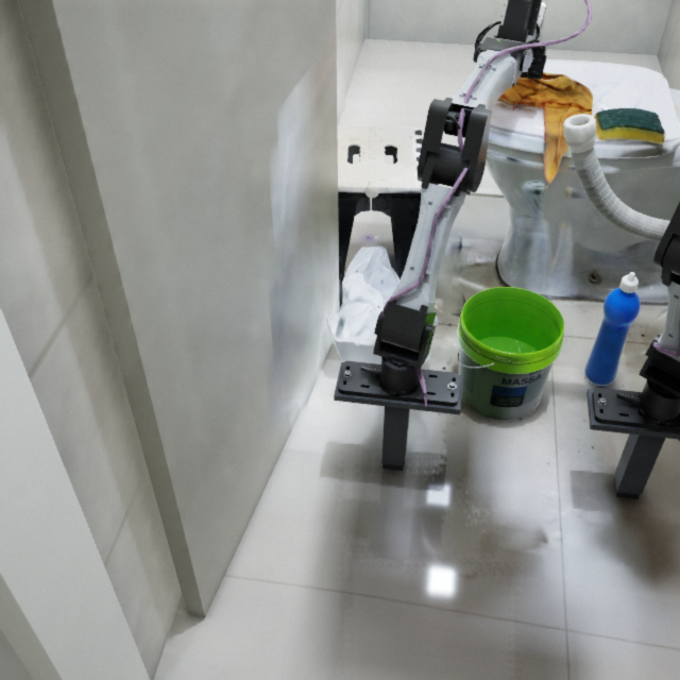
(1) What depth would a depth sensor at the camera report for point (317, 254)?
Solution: It's 1.46 m away.
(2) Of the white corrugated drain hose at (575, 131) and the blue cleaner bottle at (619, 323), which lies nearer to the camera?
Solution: The white corrugated drain hose, by the look of it.
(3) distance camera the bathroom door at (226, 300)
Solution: 1.07 m, roughly.
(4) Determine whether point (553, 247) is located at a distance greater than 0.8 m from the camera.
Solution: yes
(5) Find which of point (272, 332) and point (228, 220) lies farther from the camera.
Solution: Point (272, 332) is farther.
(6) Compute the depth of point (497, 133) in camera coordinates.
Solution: It's 1.51 m away.
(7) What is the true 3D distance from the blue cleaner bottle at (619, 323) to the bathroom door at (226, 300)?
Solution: Around 0.79 m.
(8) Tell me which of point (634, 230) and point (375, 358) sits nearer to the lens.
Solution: Point (634, 230) is closer to the camera.
